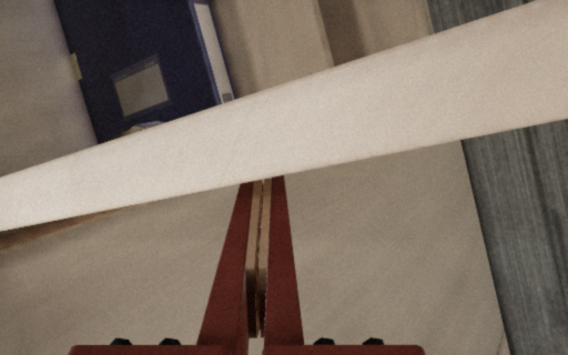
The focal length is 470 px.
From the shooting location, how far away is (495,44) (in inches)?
2.84

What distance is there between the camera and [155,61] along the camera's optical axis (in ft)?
1.90

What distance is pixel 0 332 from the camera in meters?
0.18

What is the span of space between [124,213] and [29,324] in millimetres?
68

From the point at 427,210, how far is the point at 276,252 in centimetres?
56.9

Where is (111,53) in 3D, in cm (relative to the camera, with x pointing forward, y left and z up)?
(61.8, 22.6, 16.2)

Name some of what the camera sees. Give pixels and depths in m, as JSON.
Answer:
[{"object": "cabinet door", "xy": [416, 84], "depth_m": 0.080}]

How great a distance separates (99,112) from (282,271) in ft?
2.05

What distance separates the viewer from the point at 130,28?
0.59 metres

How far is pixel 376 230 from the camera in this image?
492mm

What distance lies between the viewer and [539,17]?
0.07 metres

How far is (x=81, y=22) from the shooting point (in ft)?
2.08

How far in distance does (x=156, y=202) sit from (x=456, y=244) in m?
0.58

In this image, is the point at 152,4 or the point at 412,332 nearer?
the point at 412,332

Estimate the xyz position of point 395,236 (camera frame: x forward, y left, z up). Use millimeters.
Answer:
(530, -126, -67)

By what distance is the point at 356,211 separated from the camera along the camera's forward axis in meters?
0.46

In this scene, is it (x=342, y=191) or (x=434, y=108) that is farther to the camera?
(x=342, y=191)

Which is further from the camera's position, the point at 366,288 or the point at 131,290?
the point at 366,288
